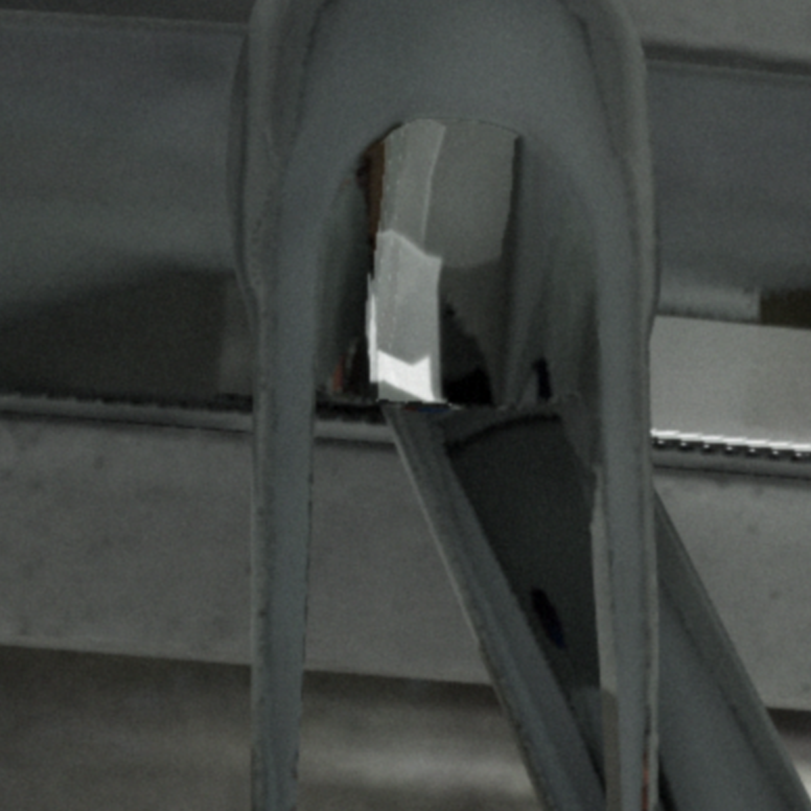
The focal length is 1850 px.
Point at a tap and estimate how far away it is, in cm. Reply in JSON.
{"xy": [452, 241], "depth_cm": 17.8}
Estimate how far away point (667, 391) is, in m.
0.264
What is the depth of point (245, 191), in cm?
17.7
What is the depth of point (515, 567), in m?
0.207
